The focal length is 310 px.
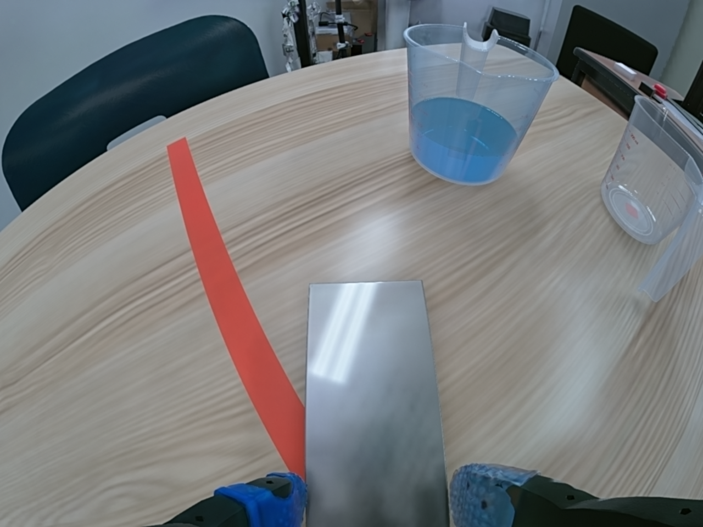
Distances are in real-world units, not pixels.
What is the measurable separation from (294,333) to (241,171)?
5.11 inches

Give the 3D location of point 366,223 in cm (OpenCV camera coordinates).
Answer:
(0.8, -2.3, 17.7)

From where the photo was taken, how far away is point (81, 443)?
4.00 inches

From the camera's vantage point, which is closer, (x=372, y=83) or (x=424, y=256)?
(x=424, y=256)

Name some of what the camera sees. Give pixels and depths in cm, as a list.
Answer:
- clear measuring cup (462, 83): 12.7 cm

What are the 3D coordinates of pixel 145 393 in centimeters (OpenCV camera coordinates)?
(-10.3, 6.5, 12.2)

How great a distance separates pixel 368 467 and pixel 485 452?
63 millimetres

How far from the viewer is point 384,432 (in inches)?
3.39

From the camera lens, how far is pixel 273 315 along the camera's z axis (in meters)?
0.146

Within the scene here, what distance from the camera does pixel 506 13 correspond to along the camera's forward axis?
1081 mm

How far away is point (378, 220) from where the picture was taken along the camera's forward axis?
0.178 m

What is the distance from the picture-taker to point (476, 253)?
0.540ft

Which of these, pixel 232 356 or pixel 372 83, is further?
pixel 372 83

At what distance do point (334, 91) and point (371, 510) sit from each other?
315mm

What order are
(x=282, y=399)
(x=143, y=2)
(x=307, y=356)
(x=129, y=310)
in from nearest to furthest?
(x=307, y=356)
(x=282, y=399)
(x=129, y=310)
(x=143, y=2)

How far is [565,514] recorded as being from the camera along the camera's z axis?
0.113 feet

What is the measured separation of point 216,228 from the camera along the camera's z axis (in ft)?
0.582

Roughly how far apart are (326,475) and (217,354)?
0.083m
